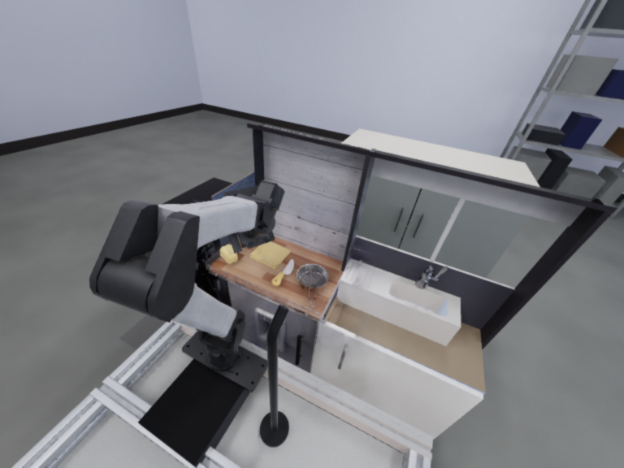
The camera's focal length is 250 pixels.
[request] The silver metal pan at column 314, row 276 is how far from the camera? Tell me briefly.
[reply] Maybe 0.816 m.
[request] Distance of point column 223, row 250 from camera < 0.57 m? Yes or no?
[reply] no
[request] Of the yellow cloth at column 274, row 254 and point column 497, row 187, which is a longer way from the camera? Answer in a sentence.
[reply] It's the yellow cloth at column 274, row 254.
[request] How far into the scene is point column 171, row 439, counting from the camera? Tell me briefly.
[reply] Looks like 0.462 m.
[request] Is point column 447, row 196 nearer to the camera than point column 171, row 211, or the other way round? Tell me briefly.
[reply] Going with point column 171, row 211.
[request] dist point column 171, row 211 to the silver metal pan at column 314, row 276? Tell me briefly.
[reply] approx 0.558 m
